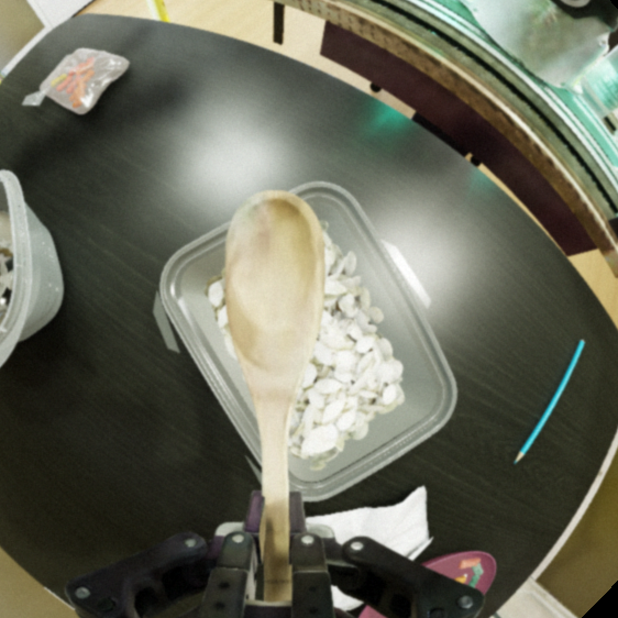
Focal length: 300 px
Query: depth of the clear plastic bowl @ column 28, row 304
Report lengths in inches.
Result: around 5.5 inches
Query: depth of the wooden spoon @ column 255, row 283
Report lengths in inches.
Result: around 5.2 inches
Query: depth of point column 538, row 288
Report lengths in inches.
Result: around 10.6 inches
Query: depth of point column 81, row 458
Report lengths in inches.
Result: around 8.2 inches
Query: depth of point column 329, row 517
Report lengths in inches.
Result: around 9.0 inches
